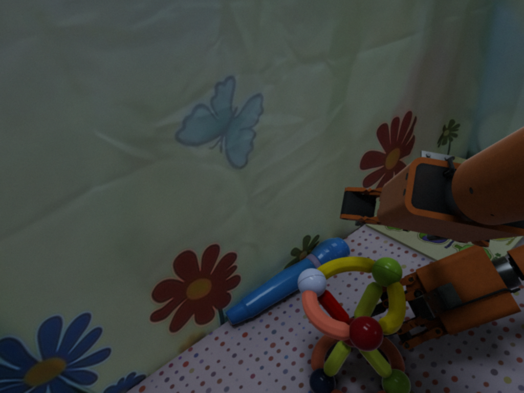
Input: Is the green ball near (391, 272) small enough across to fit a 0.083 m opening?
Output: Yes.
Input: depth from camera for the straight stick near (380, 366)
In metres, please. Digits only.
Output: 0.467
